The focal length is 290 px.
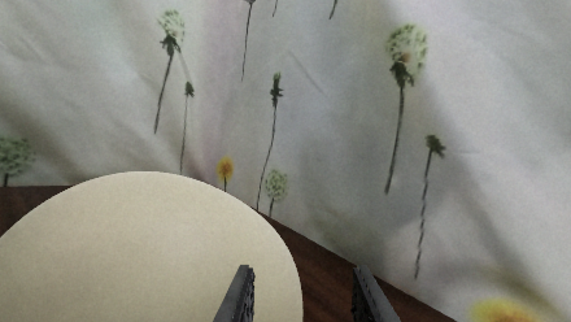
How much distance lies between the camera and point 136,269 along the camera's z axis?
0.15 m

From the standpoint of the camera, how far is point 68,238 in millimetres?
158

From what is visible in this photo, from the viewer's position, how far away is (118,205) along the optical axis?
176 mm

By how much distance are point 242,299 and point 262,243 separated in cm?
10.2

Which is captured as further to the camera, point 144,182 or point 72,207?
point 144,182

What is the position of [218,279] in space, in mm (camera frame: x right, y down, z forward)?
(-37, 66, 168)

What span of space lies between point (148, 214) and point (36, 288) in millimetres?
56

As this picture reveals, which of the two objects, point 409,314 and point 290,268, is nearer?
point 290,268

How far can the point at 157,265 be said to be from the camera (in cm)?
15.6

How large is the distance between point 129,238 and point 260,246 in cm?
8.1

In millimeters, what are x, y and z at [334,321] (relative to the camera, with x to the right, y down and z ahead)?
(58, 188, 351)

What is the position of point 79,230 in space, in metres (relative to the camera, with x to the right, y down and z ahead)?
(-0.109, 0.037, 0.161)

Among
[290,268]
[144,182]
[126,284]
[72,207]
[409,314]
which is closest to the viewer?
[126,284]

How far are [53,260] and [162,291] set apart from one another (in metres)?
0.06

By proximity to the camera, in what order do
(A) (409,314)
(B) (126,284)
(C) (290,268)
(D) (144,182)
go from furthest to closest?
(A) (409,314) → (C) (290,268) → (D) (144,182) → (B) (126,284)

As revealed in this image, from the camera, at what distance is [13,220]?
416 mm

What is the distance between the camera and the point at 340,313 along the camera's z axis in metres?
0.37

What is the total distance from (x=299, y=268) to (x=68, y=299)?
354mm

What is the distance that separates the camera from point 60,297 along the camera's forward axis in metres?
0.14

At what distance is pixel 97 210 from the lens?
17.1 cm

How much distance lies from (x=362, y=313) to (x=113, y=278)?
0.12 metres

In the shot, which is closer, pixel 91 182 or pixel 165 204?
pixel 165 204

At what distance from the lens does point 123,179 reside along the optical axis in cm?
20.6
